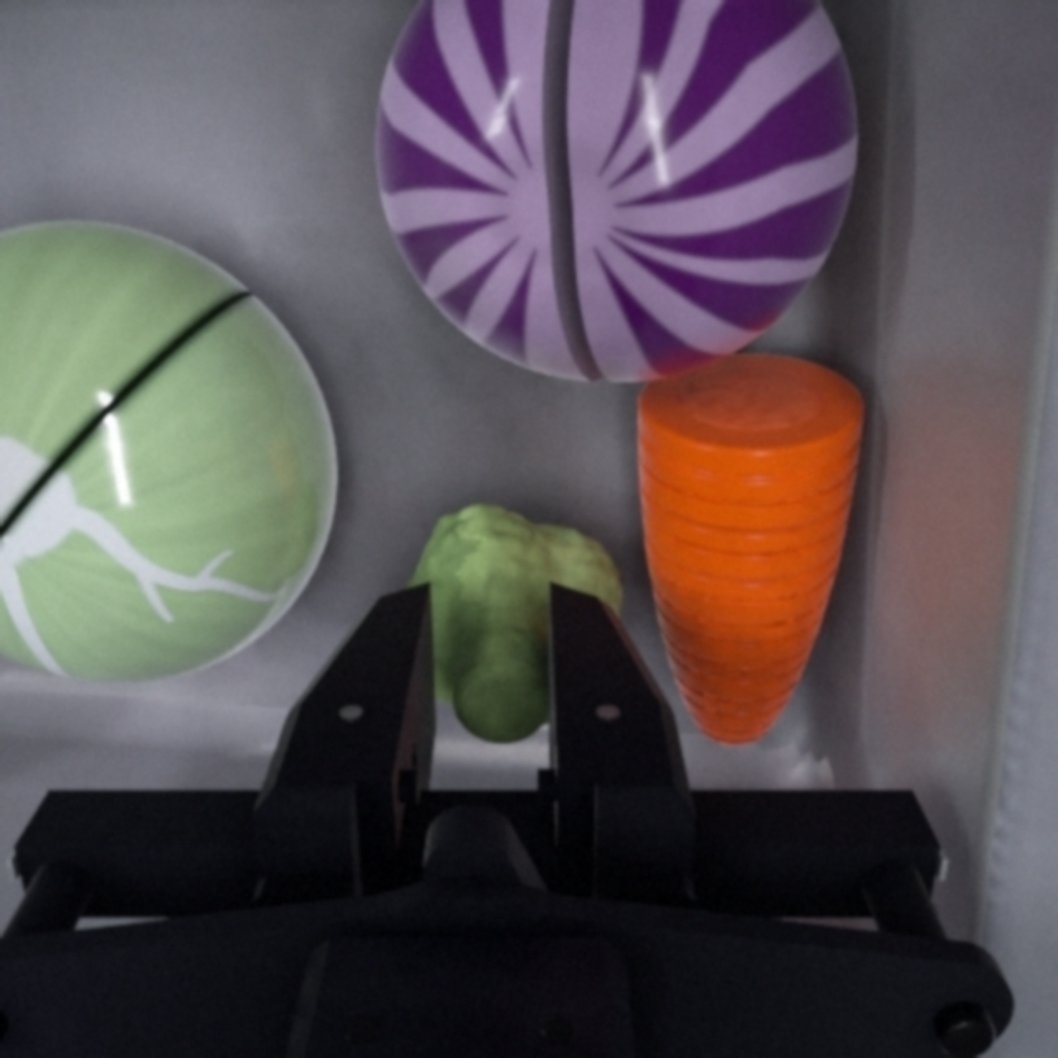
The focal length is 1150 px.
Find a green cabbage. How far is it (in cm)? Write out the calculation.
Pixel: (171, 572)
Opposite edges: (40, 670), (320, 390)
Span in the image = √((320 - 40)² + (670 - 390)²) = 396 px
Actual span ≈ 5.6 cm
Depth = focal length × actual span / span in the image = 1150 × 5.6 / 396 = 16.3 cm
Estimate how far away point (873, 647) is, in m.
0.17
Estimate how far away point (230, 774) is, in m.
0.21
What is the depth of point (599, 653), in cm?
14.3
